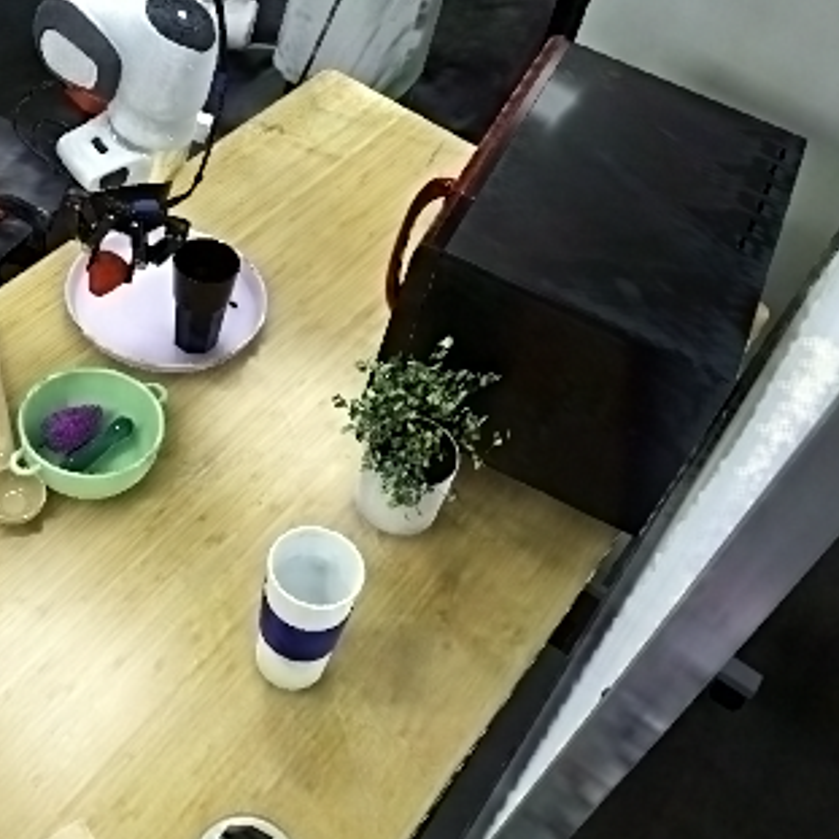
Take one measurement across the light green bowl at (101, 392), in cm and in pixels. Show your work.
Actual span ≈ 15.1 cm
Edge pixels: (18, 418), (159, 446)
Span in pixels = √((159 − 18)² + (446 − 418)²) = 144 px
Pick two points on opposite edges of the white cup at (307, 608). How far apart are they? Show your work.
Actual span ≈ 8.2 cm
Edge pixels: (261, 601), (350, 616)
Span in pixels = √((350 − 261)² + (616 − 601)²) = 90 px
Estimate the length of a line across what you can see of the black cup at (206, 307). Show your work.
Actual span ≈ 13.8 cm
Edge pixels: (206, 238), (206, 352)
Span in pixels = 352 − 238 = 114 px
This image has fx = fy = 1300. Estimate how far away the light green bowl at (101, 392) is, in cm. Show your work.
Depth = focal length × actual span ÷ span in pixels = 1300 × 15.1 ÷ 144 = 136.3 cm
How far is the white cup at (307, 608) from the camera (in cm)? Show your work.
Depth = focal length × actual span ÷ span in pixels = 1300 × 8.2 ÷ 90 = 118.4 cm
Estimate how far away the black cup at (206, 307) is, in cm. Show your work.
Depth = focal length × actual span ÷ span in pixels = 1300 × 13.8 ÷ 114 = 157.4 cm
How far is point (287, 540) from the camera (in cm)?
120.2
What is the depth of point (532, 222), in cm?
137.9
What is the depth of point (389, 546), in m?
1.405
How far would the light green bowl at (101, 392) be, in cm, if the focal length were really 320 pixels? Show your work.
Depth = focal length × actual span ÷ span in pixels = 320 × 15.1 ÷ 144 = 33.6 cm
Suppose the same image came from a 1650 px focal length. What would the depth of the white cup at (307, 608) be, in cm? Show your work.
Depth = focal length × actual span ÷ span in pixels = 1650 × 8.2 ÷ 90 = 150.3 cm
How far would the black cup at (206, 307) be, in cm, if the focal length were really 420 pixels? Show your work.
Depth = focal length × actual span ÷ span in pixels = 420 × 13.8 ÷ 114 = 50.8 cm
